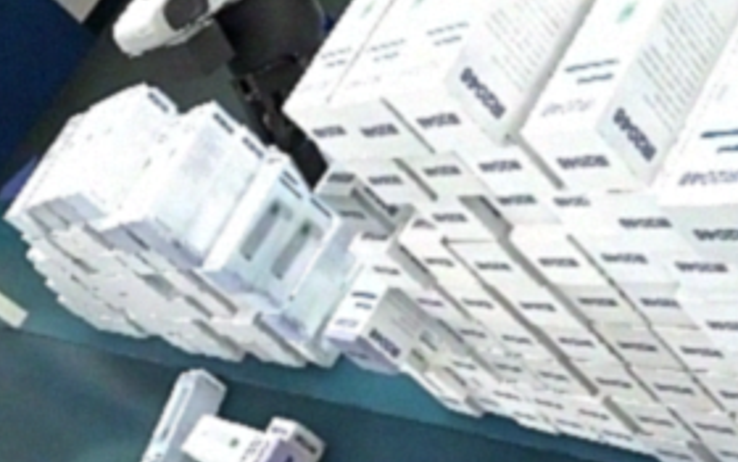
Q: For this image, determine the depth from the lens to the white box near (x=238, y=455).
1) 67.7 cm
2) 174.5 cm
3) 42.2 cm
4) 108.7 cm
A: 4
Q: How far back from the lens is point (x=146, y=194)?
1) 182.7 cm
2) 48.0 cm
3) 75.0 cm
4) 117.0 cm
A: 4
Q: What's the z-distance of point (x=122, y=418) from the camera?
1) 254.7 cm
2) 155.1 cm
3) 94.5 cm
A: 2
